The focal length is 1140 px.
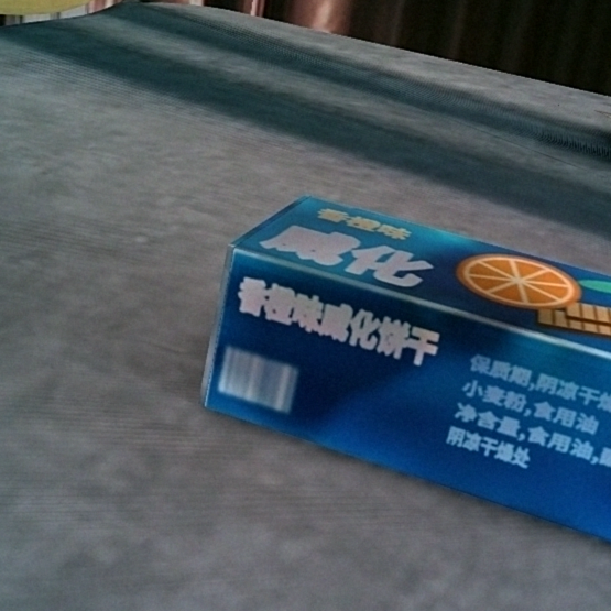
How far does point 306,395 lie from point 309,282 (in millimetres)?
30

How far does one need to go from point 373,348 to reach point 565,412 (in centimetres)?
4.8

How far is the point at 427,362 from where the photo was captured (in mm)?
274

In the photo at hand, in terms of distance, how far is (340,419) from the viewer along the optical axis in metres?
0.29

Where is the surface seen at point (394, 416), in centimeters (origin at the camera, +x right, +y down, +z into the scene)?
(2.2, 2.7, 28.2)

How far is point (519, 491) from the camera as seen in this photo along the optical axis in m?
0.28

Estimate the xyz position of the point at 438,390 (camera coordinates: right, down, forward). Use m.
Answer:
(0.032, 0.020, 0.275)

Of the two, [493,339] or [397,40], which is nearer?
[493,339]

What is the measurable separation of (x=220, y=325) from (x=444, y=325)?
0.06m

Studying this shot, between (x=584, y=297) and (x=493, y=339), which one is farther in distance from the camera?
(x=584, y=297)

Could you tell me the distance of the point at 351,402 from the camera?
285mm

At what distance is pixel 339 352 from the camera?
282 mm

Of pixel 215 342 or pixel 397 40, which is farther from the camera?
pixel 397 40

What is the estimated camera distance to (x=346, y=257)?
0.950ft

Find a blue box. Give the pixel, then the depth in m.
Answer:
(400, 323), 0.274 m

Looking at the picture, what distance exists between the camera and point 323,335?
28.2 centimetres

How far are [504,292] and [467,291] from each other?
0.034 ft

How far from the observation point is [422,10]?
107.9 cm
